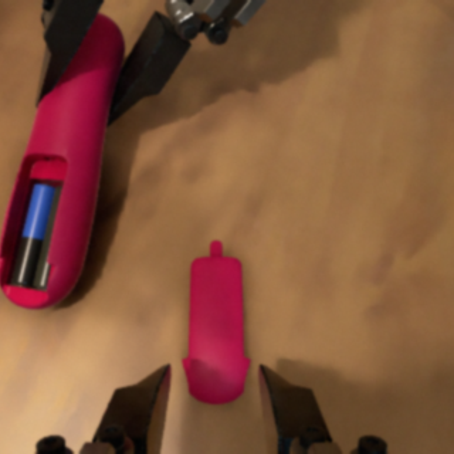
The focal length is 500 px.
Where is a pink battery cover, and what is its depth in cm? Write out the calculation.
Position in the image: (217, 346)
Opposite edges: (212, 404), (225, 257)
Size in the image = sqrt((225 - 212)^2 + (404 - 257)^2) = 148 px
True size: about 6.2 cm
Depth = focal length * true size / size in the image = 500 * 6.2 / 148 = 20.9 cm
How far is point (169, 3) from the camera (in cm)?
21.0
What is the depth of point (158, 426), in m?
0.143
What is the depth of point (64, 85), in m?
0.208
